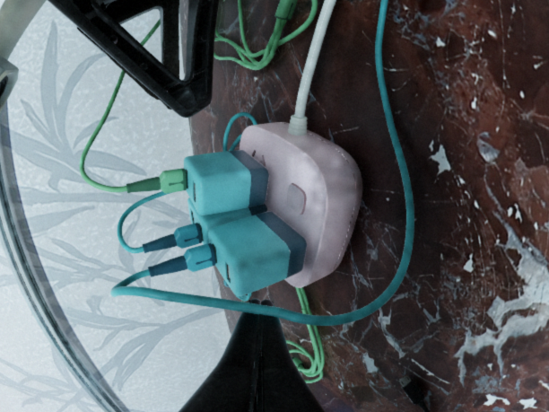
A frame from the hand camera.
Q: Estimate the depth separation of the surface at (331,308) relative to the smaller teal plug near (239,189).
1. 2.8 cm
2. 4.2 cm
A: 2
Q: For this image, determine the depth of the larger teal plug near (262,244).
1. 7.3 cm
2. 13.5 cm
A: 2
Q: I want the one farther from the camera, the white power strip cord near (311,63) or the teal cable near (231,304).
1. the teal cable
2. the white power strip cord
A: 2
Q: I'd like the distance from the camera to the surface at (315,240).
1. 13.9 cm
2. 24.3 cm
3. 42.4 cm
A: 1
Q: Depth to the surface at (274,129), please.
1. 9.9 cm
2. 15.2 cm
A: 2
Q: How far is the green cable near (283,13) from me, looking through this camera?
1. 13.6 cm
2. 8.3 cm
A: 1
